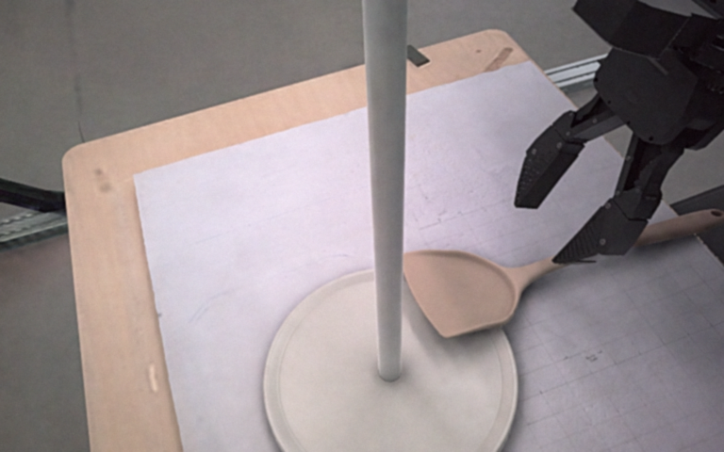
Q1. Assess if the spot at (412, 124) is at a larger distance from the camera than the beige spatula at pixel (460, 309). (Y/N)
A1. Y

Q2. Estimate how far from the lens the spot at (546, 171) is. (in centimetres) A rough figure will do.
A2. It's 53 centimetres away.

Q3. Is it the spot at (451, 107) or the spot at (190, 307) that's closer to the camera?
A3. The spot at (190, 307), it seems.

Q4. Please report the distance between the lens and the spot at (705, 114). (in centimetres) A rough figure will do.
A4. Depth: 42 centimetres.

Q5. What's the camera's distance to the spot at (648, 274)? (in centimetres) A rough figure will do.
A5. Somewhere near 57 centimetres.

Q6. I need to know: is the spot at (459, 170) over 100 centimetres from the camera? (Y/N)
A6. N

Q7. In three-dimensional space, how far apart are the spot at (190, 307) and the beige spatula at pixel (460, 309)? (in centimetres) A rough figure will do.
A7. About 25 centimetres, straight-line.

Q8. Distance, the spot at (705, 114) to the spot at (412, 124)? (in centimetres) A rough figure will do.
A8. 35 centimetres

